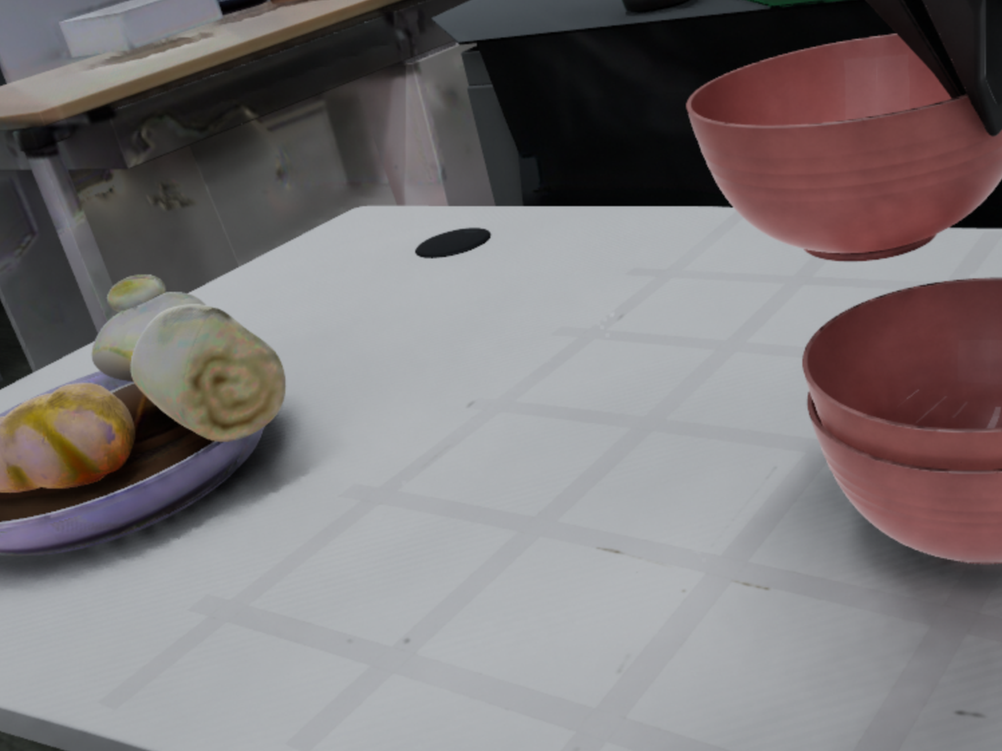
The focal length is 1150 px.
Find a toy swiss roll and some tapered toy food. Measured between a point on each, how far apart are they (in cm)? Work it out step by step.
Toy swiss roll: pixel (231, 360), depth ≈ 55.1 cm
Tapered toy food: pixel (43, 426), depth ≈ 55.6 cm
Offset across the image ≈ 9.7 cm
Depth offset = 55.6 - 55.1 = 0.5 cm
Total distance = sqrt(offset across the image^2 + depth offset^2) = sqrt(9.7^2 + 0.5^2) = 9.7 cm
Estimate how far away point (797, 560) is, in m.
0.435
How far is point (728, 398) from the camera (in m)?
0.565
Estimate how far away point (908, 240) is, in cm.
38.3
